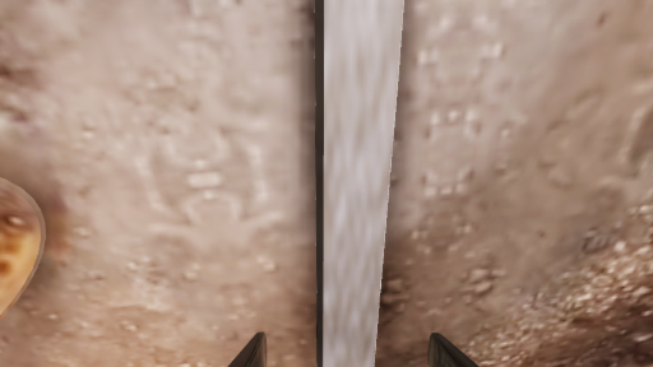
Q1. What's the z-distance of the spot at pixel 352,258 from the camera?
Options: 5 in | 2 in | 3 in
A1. 3 in

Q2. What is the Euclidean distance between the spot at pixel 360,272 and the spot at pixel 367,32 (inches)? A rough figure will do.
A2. 3 in

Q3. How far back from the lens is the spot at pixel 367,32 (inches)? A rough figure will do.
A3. 2 in

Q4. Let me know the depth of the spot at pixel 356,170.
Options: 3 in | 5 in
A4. 3 in

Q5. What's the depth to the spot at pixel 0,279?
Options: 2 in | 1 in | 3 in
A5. 3 in

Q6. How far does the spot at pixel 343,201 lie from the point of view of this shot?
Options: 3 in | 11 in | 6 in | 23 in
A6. 3 in

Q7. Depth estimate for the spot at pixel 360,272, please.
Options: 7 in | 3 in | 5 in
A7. 3 in

